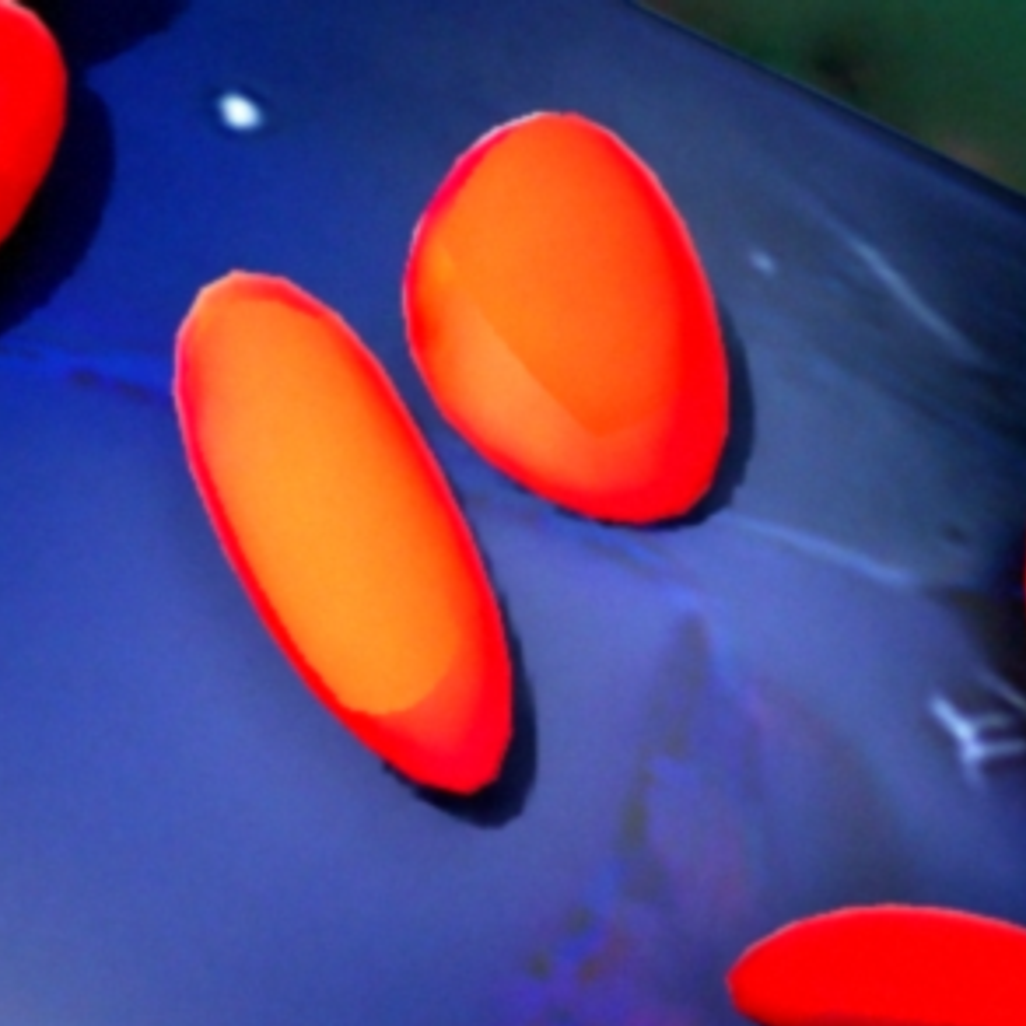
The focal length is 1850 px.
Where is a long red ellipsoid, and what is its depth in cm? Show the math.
Pixel: (264, 418)
Endpoints: (241, 587), (447, 484)
Span in pixels = sqrt((447 - 241)**2 + (587 - 484)**2) = 230 px
Real span ~ 4.1 cm
Distance from the camera = focal length * real span / span in pixels = 1850 * 4.1 / 230 = 33.0 cm
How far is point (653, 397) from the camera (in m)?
0.319
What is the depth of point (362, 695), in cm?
29.3
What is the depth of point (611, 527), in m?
0.334
